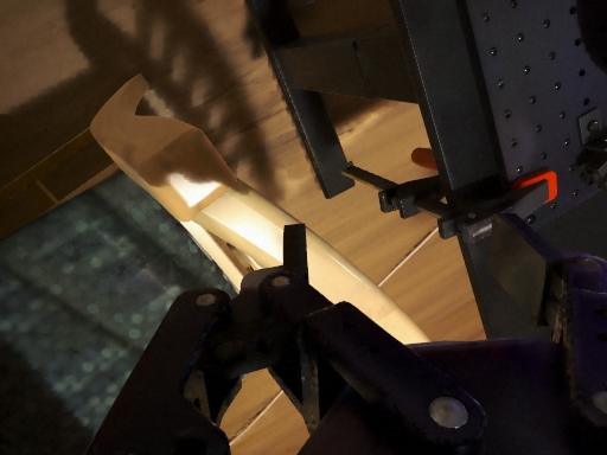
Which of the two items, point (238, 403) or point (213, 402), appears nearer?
point (213, 402)

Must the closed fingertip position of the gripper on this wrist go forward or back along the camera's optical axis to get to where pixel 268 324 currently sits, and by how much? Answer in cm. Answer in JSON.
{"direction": "back", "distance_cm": 5.5}

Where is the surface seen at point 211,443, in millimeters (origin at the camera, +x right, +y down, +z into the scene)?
(-15, 34, 76)

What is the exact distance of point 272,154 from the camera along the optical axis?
3.640 feet

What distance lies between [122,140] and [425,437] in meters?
0.261

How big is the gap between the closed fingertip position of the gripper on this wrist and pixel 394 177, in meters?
1.086

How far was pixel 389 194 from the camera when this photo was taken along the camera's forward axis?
46.8cm

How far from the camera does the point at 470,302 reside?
1.457 metres

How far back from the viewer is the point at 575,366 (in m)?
0.082

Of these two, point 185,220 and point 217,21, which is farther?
point 217,21

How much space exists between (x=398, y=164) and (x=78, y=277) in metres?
0.856

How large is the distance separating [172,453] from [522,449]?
0.054 m

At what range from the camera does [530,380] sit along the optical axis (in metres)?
0.088

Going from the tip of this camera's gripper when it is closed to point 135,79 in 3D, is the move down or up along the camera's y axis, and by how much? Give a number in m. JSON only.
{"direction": "up", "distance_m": 0.279}

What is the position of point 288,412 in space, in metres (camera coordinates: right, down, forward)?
(-0.042, 0.528, 1.368)

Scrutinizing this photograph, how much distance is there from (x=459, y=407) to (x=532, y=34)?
0.376m

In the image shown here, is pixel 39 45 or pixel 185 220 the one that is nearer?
pixel 185 220

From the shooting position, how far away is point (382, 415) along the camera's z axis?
0.080m

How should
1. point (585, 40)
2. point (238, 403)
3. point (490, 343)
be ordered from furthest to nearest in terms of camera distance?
point (238, 403) > point (585, 40) > point (490, 343)

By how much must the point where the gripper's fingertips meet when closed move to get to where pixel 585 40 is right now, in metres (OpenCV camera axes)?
(0.194, -0.153, 0.213)

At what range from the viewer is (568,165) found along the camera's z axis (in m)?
0.420

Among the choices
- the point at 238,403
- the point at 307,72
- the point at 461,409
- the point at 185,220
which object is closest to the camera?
the point at 461,409

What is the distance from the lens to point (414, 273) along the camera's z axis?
53.24 inches

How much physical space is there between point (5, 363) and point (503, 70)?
62.4 cm

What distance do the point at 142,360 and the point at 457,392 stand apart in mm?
59

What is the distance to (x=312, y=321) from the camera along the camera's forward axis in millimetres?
97

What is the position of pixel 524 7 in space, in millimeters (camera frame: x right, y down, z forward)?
(165, -165, 359)
